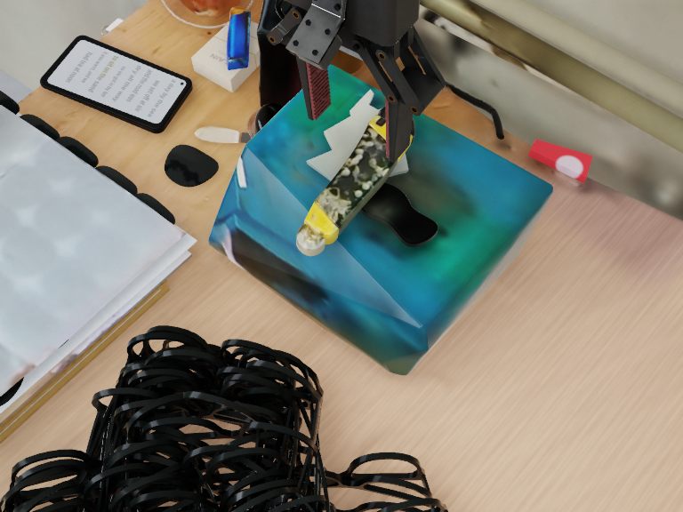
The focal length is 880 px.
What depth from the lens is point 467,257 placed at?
0.765 metres

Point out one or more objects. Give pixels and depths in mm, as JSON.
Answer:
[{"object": "black phone", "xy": [136, 79], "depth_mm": 982}, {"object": "dark lens", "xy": [180, 161], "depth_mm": 932}]

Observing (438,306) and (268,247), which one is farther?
(268,247)

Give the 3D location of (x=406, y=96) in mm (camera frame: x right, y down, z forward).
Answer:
(45, -111, 608)

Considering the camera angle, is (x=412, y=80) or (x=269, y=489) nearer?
(x=412, y=80)

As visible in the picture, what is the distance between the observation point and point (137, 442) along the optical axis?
70.4 centimetres

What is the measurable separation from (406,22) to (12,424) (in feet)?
1.621

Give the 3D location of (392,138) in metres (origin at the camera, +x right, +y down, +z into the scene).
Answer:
(0.039, -0.089, 0.666)

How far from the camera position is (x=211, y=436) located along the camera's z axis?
71.5cm

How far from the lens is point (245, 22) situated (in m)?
0.996

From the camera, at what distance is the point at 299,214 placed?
78.1 centimetres

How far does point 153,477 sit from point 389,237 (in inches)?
11.07

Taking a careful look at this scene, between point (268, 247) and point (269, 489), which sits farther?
point (268, 247)

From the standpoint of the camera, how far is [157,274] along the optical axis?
2.644ft

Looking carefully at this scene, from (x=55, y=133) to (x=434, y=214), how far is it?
1.296ft

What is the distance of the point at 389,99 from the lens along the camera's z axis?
62.3 cm

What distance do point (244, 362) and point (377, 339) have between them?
0.416 ft

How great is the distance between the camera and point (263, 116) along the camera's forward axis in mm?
922
